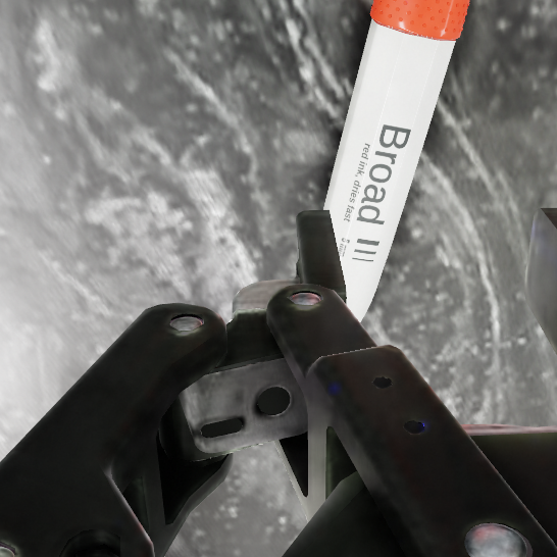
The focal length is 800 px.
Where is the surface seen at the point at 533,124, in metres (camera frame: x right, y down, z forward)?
(0.068, -0.041, 0.213)

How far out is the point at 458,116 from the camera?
21.1 cm

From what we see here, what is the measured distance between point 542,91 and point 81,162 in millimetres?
124

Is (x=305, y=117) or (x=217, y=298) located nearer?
(x=305, y=117)

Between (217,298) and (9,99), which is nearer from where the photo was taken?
(9,99)

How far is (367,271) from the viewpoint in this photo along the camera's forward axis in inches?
8.56

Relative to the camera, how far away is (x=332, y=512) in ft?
0.29

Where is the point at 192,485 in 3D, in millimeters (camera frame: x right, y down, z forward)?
(-13, 31, 121)

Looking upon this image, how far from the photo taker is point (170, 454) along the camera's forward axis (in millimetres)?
124

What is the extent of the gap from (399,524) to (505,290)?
6.62 inches

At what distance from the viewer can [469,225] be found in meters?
0.23

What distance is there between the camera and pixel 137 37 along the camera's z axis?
0.660 ft

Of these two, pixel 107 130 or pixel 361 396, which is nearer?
pixel 361 396

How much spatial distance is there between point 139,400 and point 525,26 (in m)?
0.15

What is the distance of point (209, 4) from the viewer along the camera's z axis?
19.7 cm

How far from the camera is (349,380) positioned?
0.314ft

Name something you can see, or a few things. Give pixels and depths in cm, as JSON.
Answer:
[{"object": "marker", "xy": [372, 130], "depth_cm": 19.8}]

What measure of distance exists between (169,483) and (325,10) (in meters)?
0.13
